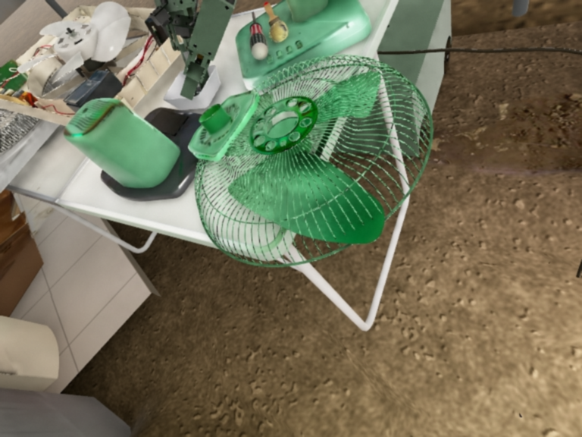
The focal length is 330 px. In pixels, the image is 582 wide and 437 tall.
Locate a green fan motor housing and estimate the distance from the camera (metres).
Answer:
(112,124), 0.496 metres

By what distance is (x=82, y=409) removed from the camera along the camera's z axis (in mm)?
1124

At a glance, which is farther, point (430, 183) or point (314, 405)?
point (430, 183)

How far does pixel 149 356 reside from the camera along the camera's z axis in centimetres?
127.3

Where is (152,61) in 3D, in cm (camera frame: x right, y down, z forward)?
(-30.7, -34.9, 73.7)

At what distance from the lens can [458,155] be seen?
3.857 feet

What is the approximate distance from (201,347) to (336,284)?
0.546m

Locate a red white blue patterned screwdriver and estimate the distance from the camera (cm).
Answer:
(259, 47), 59.6 cm

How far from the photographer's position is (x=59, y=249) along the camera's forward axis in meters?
1.781

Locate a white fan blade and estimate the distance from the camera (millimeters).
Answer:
(100, 43), 762 millimeters

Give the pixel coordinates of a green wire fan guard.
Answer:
[298, 129]

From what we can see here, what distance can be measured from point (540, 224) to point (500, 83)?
1.992 ft

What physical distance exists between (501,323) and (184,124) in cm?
92.5

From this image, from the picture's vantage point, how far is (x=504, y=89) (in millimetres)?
1237

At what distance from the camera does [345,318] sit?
1049 mm

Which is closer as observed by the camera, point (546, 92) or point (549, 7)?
point (546, 92)

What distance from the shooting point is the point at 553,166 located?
1027mm

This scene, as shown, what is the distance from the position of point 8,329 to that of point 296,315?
1135 mm

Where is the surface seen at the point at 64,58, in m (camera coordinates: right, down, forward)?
(-0.524, -0.370, 0.766)

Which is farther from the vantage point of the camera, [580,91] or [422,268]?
[580,91]

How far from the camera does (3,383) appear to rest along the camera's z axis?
1.190 metres
